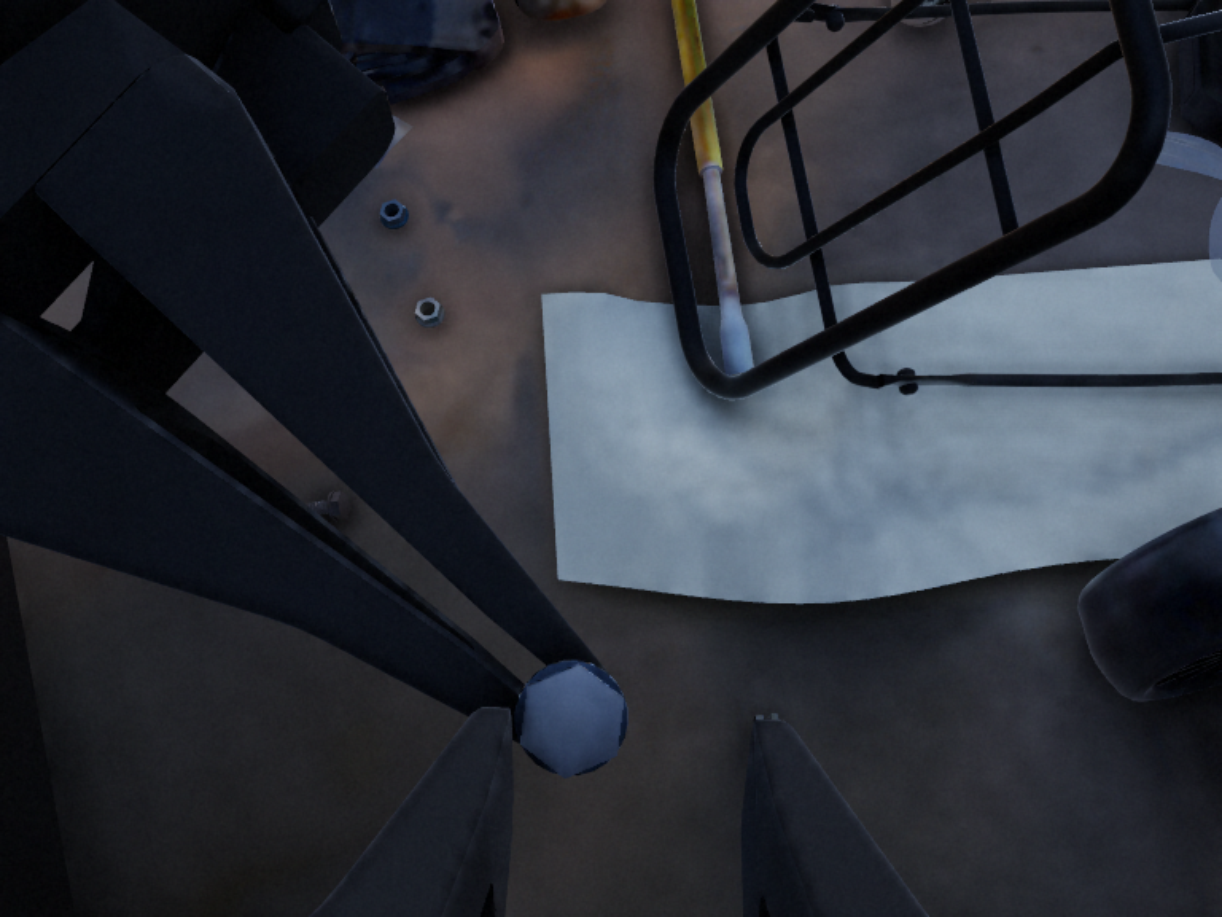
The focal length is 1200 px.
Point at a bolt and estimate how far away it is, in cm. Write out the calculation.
Location: (592, 726)
Endpoints: (572, 661), (572, 775)
Size in the image = 775 - 661 = 114 px
Actual size ~ 1.2 cm
Depth = focal length * actual size / size in the image = 1200 * 1.2 / 114 = 12.6 cm
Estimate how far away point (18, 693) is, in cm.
41.9
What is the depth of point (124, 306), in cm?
15.8
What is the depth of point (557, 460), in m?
0.492
